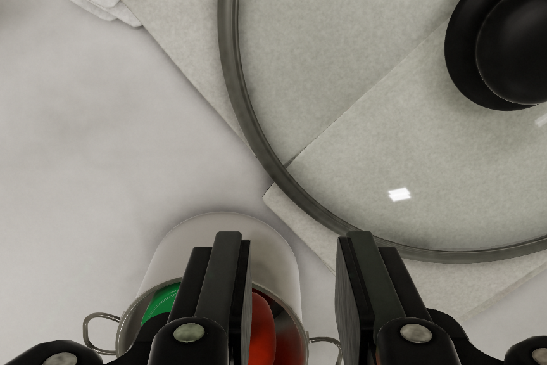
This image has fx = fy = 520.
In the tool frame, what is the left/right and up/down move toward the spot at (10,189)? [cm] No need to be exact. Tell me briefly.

Shift 15 cm to the left and 3 cm down.

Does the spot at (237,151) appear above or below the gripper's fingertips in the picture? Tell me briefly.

In the picture, the spot at (237,151) is above the gripper's fingertips.

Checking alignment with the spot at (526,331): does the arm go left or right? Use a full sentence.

Relative to the gripper, the spot at (526,331) is on the right.

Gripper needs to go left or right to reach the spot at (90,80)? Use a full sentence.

In this image, the spot at (90,80) sits on the gripper's left.

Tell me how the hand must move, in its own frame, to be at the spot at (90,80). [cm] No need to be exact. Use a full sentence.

Move 10 cm to the left, 3 cm up and 14 cm forward.

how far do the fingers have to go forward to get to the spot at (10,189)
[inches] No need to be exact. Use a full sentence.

Only counting the approach direction, the spot at (10,189) is forward of the fingertip plane by 6 in.

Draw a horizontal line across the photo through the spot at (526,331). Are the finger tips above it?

Yes.

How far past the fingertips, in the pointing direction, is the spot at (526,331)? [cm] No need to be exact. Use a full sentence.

Depth-wise, along the approach, the spot at (526,331) lies in front of the fingers by 16 cm.

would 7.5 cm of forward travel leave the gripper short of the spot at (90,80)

Yes.

